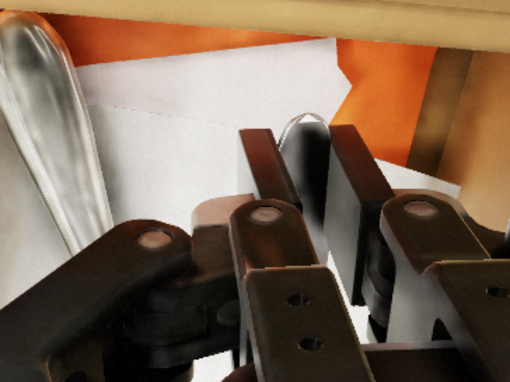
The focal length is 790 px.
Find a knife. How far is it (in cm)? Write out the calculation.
Position in the image: (65, 135)
Endpoints: (14, 143), (87, 114)
Span in the image = √((87 - 14)² + (143 - 114)²) = 79 px
Physical span ≈ 1.9 cm
Distance from the camera = focal length × physical span / span in the image = 790 × 1.9 / 79 = 19.0 cm
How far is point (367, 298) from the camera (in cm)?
13.8
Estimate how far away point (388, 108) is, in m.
0.202
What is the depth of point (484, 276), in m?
0.101
